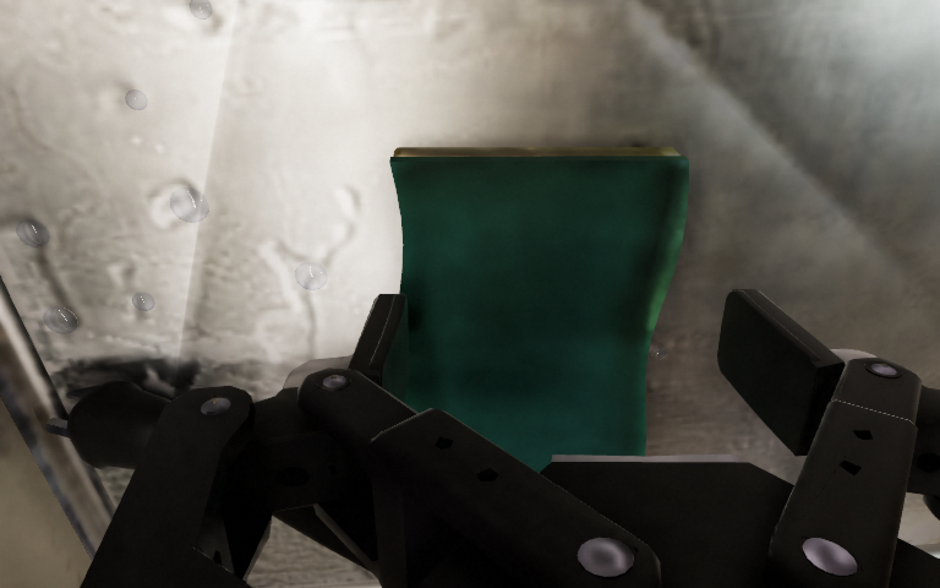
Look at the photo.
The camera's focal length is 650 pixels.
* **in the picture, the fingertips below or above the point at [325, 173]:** below
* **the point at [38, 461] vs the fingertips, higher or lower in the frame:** lower
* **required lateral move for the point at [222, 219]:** left
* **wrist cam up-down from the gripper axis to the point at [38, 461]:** down 5cm
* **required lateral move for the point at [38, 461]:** left
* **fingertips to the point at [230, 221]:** left 9cm, up 2cm, forward 2cm
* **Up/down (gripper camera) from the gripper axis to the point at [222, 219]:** up
